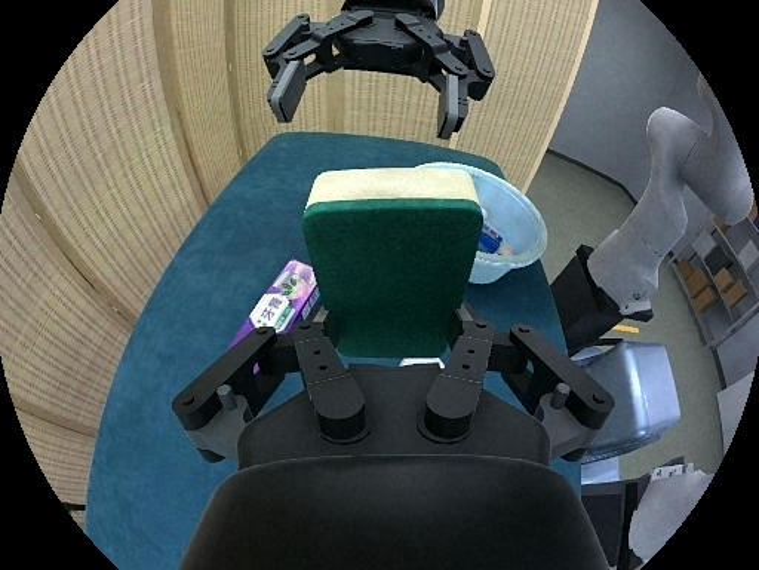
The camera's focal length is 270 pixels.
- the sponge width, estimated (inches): 2.6
